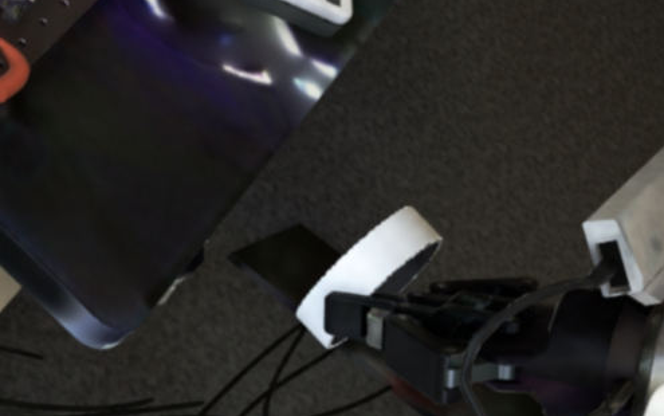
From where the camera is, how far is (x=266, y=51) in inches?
56.47

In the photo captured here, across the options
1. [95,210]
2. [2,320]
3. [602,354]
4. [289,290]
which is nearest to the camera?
[602,354]

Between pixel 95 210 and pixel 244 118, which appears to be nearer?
pixel 95 210

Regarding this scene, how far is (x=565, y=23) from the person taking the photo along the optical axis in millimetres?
3002

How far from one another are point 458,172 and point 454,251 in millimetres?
124

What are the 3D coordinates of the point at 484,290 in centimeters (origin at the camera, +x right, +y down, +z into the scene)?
(8.0, 4.3, 113.9)

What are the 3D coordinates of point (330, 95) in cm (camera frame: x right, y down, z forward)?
(-0.2, -13.5, 262.8)

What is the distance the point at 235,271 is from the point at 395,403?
0.24m

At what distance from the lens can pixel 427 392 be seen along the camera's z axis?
1059 millimetres

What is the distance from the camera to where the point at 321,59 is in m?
1.46

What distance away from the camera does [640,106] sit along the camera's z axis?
3015 millimetres

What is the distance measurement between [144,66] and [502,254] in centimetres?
137.0

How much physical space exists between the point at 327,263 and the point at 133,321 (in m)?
1.22

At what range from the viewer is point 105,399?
2.19 m

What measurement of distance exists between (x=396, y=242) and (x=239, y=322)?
1.23 meters

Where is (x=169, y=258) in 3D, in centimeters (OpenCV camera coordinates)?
(-9.6, 3.0, 129.1)

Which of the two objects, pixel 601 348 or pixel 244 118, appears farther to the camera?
pixel 244 118

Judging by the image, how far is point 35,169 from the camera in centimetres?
126.1

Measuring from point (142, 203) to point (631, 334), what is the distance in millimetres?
369

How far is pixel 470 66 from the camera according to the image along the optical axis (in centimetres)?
282.4

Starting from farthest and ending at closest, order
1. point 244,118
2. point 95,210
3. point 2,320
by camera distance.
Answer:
point 2,320 → point 244,118 → point 95,210

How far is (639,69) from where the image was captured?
10.033ft

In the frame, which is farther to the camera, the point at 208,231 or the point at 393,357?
the point at 208,231
